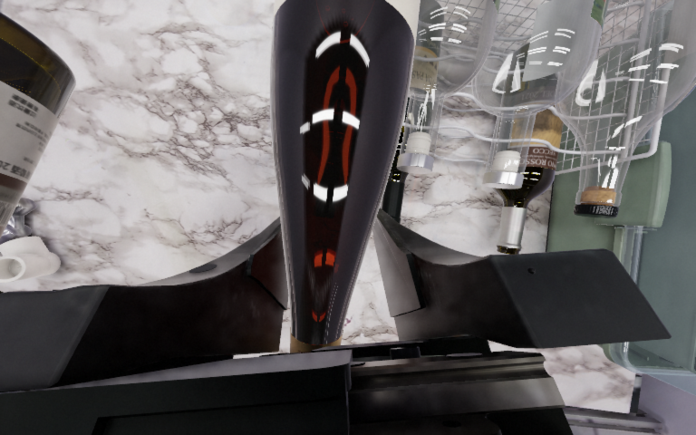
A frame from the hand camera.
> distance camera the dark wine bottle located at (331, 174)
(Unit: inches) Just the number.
3.6
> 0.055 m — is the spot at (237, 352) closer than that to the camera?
no
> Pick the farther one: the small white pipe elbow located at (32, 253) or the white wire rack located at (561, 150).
small white pipe elbow
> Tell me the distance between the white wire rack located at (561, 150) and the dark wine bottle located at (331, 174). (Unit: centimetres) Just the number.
31.0
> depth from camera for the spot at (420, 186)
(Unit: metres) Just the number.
0.352
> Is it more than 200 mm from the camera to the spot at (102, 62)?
yes
